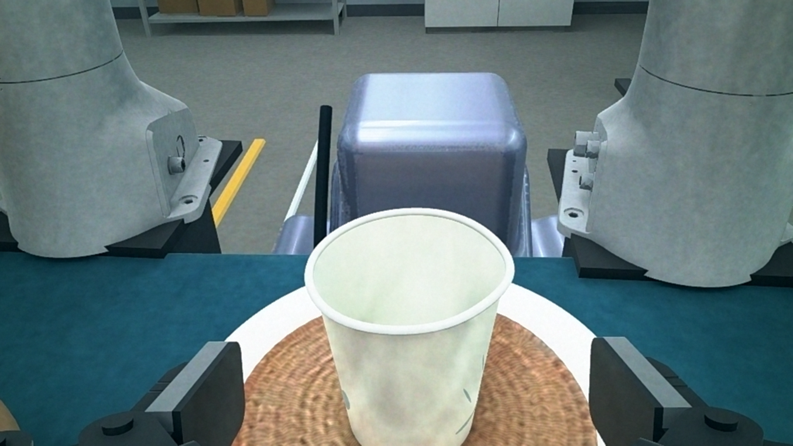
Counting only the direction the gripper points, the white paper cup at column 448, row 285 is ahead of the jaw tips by 4 in.
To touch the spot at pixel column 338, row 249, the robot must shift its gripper 1 in to the left, 0 in up and 3 in forward.
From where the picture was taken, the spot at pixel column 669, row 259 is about 17 in away.
